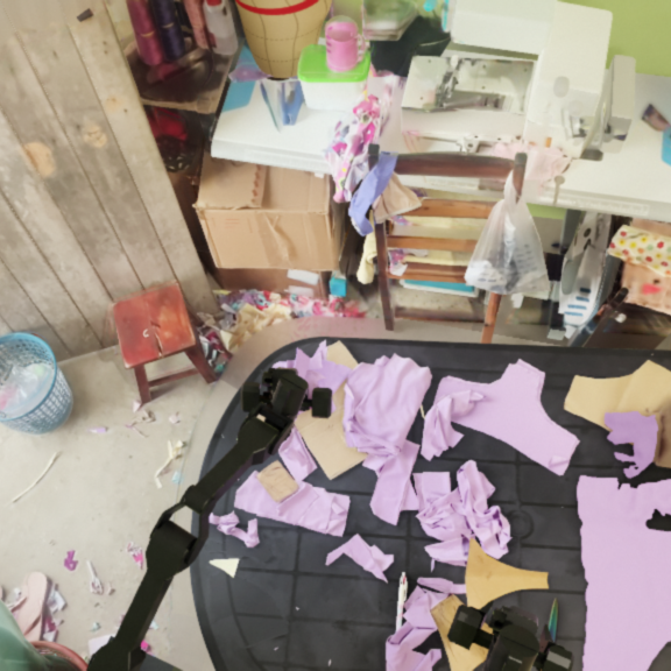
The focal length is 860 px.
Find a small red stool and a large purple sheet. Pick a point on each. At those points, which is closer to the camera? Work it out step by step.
Small red stool: at (163, 313), depth ≈ 247.8 cm
Large purple sheet: at (648, 585), depth ≈ 166.3 cm
Comparison: 166.3 < 247.8
Closer to the camera: large purple sheet
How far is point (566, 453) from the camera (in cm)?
179.3
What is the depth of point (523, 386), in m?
1.860
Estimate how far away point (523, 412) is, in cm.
183.6
